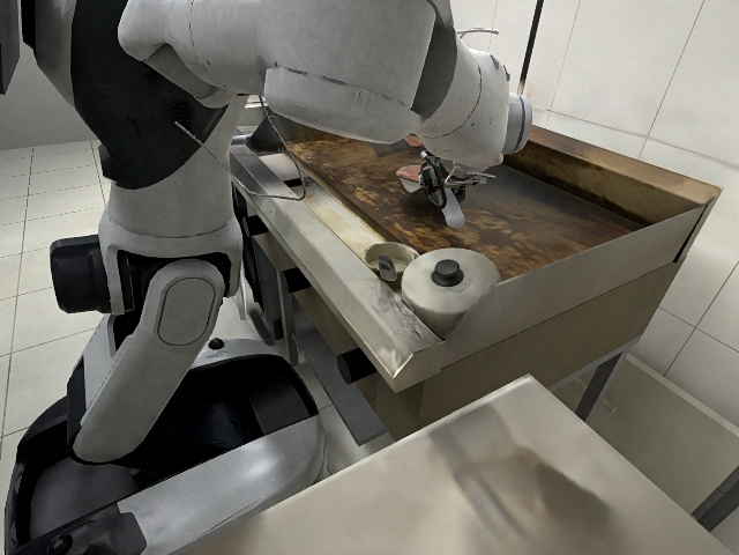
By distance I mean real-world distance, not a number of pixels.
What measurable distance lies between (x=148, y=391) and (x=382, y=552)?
693 millimetres

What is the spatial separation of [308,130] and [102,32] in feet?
2.602

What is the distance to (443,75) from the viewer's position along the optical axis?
0.297 m

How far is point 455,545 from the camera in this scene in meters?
0.341

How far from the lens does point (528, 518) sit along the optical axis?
36.0 centimetres

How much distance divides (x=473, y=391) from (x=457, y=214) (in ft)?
0.967

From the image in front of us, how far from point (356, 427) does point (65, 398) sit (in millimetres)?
812

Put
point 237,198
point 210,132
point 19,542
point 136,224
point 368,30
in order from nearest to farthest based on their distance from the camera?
point 368,30 < point 210,132 < point 136,224 < point 19,542 < point 237,198

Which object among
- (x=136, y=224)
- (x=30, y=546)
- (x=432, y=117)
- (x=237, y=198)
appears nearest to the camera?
(x=432, y=117)

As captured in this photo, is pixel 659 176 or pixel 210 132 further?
pixel 659 176

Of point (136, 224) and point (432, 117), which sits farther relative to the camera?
point (136, 224)

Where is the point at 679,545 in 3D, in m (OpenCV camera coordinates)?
(0.260, 0.224, 0.346)

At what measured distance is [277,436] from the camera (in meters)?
1.040

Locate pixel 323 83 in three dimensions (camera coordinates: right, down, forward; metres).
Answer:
(-0.026, -0.111, 0.237)

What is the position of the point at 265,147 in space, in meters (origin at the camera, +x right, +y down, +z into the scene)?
(-0.310, -0.386, 1.225)

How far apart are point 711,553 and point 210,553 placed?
41.2 cm

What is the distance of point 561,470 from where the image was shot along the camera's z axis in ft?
1.304

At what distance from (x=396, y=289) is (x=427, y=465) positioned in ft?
1.161

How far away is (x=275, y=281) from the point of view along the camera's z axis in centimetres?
159.7

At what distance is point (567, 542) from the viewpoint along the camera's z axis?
345 mm

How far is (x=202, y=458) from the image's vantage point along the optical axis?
3.475 ft

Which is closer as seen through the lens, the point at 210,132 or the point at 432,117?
the point at 432,117

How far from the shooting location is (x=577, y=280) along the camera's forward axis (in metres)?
0.667
